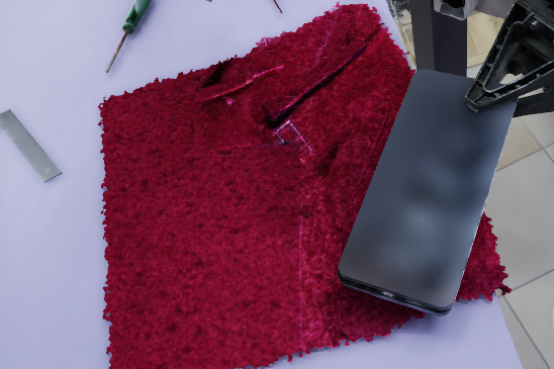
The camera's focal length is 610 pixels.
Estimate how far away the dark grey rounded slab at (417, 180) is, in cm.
38.2
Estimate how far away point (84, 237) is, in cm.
46.6
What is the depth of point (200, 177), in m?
0.47
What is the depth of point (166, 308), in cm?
42.0
